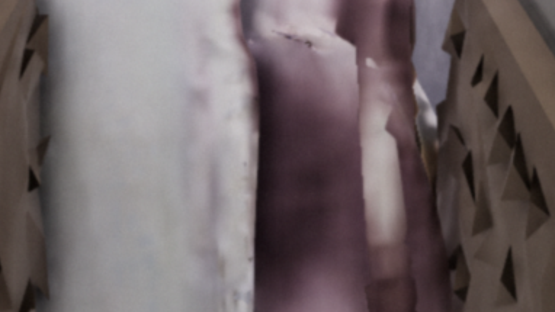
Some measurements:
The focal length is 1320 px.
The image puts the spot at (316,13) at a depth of 0.076m.
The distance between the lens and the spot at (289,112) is 0.078m.
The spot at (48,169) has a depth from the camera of 0.074m.
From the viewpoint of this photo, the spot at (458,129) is 0.077m away.
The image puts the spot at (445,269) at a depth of 0.077m.
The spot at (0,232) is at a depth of 0.063m.
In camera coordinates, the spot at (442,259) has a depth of 0.077m.
